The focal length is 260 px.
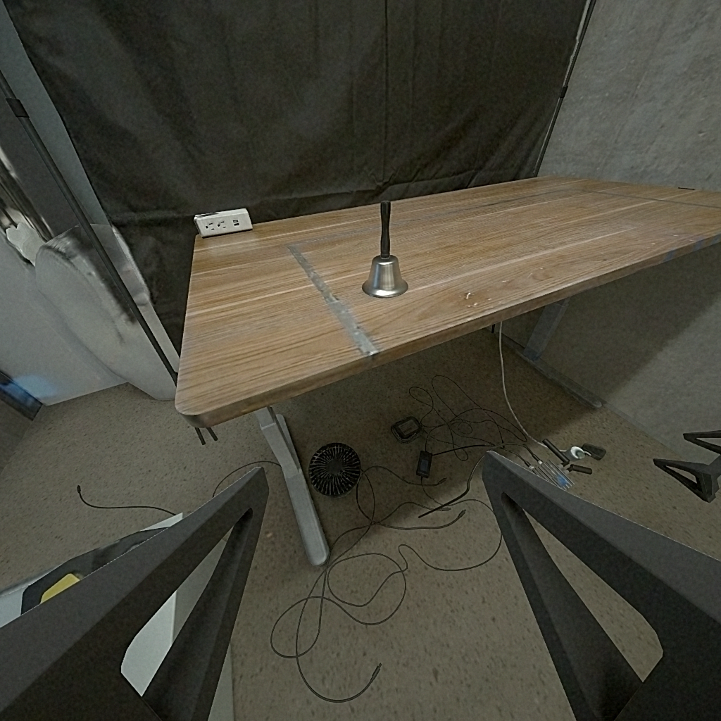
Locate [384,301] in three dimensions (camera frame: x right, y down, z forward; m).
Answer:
(0.038, -0.091, 0.400)

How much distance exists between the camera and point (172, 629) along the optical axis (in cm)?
54.3

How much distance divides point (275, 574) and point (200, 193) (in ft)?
3.93

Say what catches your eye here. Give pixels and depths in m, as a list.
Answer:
- white power outlet box [232, 222]: 0.718 m
- fan [325, 469]: 1.007 m
- handbell [388, 279]: 0.401 m

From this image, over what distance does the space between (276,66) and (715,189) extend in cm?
133.3

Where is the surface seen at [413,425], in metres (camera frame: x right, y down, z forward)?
(0.248, 0.304, 1.205)

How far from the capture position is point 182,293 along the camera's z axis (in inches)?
33.84

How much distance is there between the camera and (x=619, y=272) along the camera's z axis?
0.45m

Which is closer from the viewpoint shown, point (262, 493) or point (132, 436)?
point (262, 493)

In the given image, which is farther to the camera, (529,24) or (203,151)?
(529,24)

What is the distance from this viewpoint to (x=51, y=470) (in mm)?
1169

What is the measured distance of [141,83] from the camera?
0.59 metres

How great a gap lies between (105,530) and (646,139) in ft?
7.88

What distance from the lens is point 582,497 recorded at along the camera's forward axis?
96.8 centimetres

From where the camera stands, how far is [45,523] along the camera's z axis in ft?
3.29

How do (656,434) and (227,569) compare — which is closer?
(227,569)

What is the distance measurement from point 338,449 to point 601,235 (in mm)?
1018

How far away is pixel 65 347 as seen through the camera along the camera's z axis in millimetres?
1345
